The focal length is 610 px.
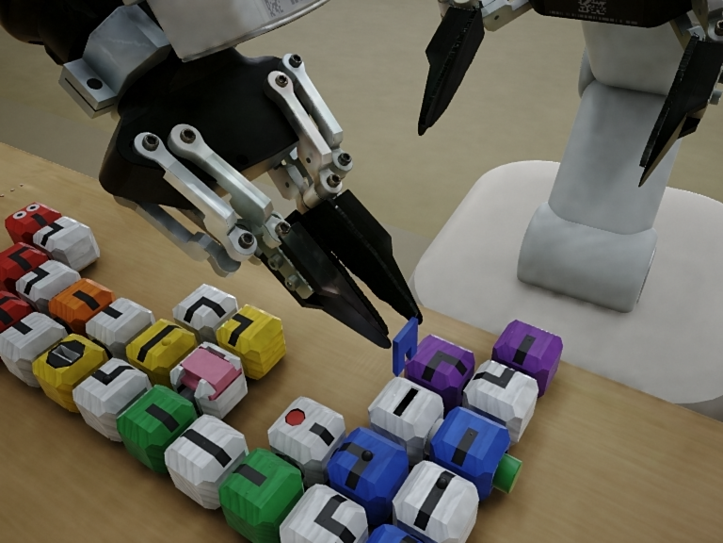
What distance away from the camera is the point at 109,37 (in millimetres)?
207

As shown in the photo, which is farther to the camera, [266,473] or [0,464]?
[0,464]

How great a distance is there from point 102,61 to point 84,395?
6.12 inches

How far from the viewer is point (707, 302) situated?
0.999 m

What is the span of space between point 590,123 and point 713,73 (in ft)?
2.721

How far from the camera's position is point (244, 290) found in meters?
0.379

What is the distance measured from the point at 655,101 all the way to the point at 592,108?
93 mm

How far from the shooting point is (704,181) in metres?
1.756

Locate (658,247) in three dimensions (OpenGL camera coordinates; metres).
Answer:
(0.535, 0.043, -1.103)

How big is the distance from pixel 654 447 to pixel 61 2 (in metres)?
0.305

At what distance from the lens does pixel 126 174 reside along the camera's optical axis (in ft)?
0.680

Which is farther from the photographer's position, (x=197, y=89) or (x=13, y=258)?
(x=13, y=258)

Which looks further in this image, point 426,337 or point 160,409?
point 426,337

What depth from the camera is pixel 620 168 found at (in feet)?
3.200

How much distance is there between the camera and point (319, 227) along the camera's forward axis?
9.99 inches

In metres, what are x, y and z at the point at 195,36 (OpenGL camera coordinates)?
(-0.051, 0.073, -0.190)

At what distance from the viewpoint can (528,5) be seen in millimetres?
294
